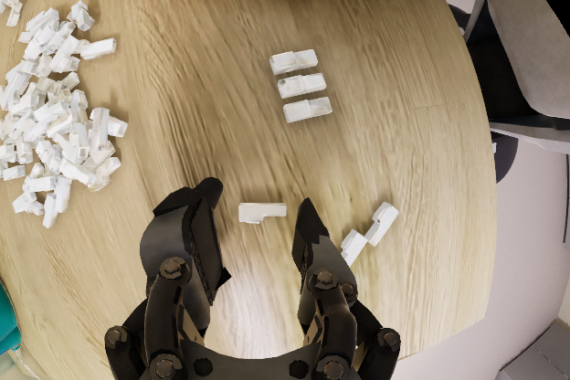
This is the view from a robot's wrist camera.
> From the tips of the fingers, how far forward along the approach axis is the connector housing at pixel x=58, y=39?
1) 33 mm
2) 58 mm
3) 104 mm
2)
> From the tips of the fingers, how far forward along the approach axis is the white plastic connector at pixel x=321, y=109?
1) 69 mm
2) 142 mm
3) 34 mm
3)
> From the tips of the fingers, how far forward along the approach axis is point x=105, y=128? (Unit: millimeters)
27 mm
> From the tips of the fingers, how far forward along the approach axis is point x=286, y=64?
1) 43 mm
2) 28 mm
1)
